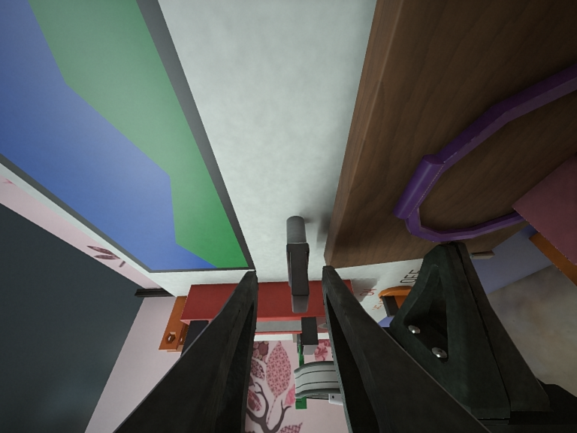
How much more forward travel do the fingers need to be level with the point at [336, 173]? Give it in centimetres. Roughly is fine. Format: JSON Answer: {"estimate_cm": 3}
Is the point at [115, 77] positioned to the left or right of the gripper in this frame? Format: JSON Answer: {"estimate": "left"}
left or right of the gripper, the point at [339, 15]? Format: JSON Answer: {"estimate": "right"}
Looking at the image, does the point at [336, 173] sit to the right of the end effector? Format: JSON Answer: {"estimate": true}
